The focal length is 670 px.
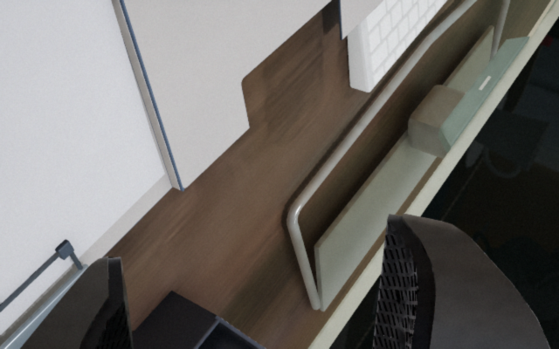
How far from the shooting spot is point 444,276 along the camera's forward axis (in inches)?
3.88

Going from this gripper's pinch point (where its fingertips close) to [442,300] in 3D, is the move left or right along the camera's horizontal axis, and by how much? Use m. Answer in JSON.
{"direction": "right", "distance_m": 0.028}

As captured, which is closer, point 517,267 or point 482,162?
point 517,267

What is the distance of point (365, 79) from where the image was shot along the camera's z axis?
558 mm

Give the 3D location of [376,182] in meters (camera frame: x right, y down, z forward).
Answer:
(0.098, 0.008, 0.678)

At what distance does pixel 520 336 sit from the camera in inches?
3.65

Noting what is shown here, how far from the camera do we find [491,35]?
2.756ft

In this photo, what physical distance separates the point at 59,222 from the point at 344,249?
37.5 cm

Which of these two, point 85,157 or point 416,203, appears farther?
point 416,203

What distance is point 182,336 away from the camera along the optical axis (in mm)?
425

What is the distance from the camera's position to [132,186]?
374 mm

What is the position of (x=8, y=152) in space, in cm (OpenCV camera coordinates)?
(-11.9, -1.0, 29.5)

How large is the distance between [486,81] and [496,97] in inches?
0.84

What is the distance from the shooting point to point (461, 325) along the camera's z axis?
3.69 inches

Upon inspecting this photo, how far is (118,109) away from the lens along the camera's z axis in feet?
1.127

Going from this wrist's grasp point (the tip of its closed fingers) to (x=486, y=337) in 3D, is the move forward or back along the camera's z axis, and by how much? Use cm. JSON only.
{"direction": "back", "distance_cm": 5.0}

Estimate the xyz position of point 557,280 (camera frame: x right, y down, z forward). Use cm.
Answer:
(20.6, 7.9, 49.7)

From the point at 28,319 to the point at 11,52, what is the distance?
0.451ft

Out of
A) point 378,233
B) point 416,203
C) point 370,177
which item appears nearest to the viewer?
point 416,203

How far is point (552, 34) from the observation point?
2.328 feet

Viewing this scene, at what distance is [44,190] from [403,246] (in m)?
0.253

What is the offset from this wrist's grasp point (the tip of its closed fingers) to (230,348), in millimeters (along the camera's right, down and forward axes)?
(-26, 92, 286)

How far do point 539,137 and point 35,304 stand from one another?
453mm

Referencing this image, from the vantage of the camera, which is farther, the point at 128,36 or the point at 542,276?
the point at 542,276

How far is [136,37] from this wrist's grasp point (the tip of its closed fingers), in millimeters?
215

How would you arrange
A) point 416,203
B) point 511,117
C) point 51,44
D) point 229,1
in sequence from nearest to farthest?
point 51,44 < point 229,1 < point 416,203 < point 511,117

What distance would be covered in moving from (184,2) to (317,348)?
25.4cm
